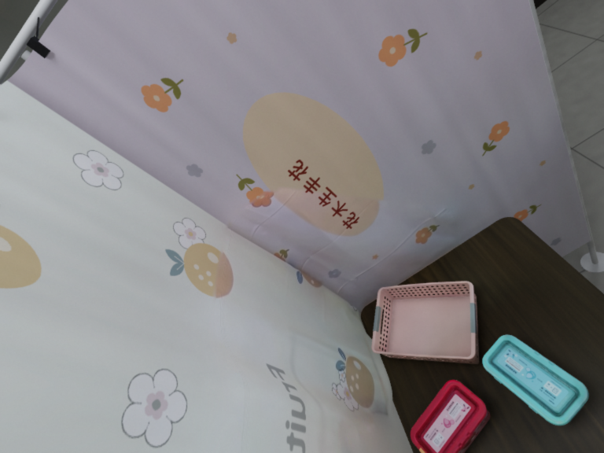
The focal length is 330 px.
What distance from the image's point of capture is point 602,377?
71.4cm

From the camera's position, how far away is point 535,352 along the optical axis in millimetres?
729

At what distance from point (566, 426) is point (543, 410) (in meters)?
0.104

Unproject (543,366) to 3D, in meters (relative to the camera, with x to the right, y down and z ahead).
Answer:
(0.523, 0.304, 0.716)

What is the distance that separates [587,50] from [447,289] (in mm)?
2104

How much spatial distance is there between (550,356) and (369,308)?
530mm

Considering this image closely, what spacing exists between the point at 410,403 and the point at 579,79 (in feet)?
7.145

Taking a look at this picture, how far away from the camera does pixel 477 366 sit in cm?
87.5

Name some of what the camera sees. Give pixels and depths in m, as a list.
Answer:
- red plastic lidded box (437,424): 0.781 m
- pink basket (436,317): 1.011 m
- turquoise plastic lidded box (506,364): 0.756 m

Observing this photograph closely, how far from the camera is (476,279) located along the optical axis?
0.995m

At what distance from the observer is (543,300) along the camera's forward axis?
85.8 centimetres

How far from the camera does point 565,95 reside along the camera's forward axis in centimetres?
196.4

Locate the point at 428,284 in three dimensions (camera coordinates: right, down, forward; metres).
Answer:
(0.380, 0.174, 0.996)

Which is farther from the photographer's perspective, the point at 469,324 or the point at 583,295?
the point at 469,324

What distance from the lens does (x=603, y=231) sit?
148.7cm

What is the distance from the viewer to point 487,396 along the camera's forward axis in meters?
0.828
